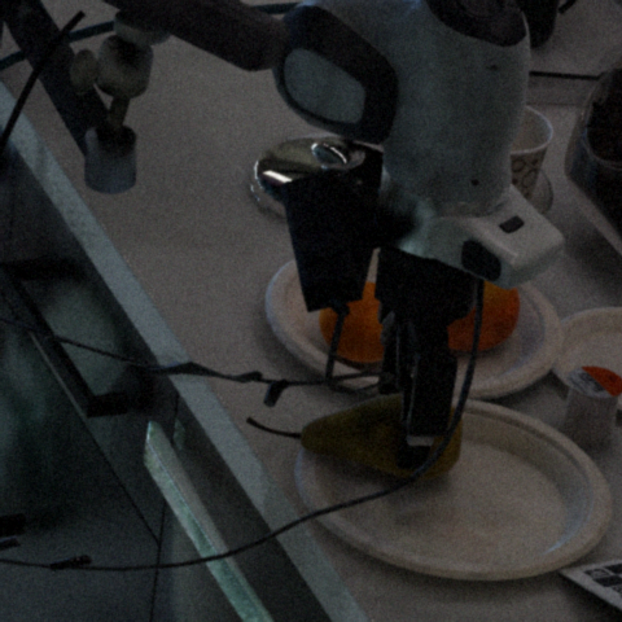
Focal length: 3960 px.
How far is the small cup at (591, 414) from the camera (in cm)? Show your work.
Real size ≈ 5.9 cm
Edge pixels: (588, 446), (597, 366)
Size in the image = √((597 − 588)² + (446 − 366)²) = 81 px
Distance = focal length × real size ÷ size in the image = 3960 × 5.9 ÷ 81 = 288.4 cm
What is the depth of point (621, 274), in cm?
309.6
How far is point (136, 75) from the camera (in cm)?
229.6
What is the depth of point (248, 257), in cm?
303.7
